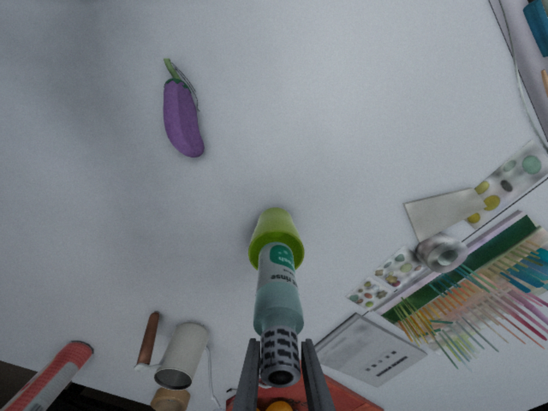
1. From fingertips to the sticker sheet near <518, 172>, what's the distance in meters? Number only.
0.435
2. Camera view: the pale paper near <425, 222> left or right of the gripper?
right
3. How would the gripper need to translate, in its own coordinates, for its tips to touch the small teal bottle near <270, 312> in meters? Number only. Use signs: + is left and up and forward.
(0.008, 0.021, 0.011)
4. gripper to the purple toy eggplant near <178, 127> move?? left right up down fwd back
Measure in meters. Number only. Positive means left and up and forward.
(0.121, 0.196, 0.095)
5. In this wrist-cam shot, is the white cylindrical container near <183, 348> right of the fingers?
no
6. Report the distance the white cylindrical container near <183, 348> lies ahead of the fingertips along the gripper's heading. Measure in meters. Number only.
0.223
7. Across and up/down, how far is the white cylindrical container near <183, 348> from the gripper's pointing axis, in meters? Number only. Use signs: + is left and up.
(0.185, -0.188)
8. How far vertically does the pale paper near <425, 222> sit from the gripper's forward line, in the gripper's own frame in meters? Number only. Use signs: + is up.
0.070
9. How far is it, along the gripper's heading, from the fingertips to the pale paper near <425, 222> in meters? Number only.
0.178
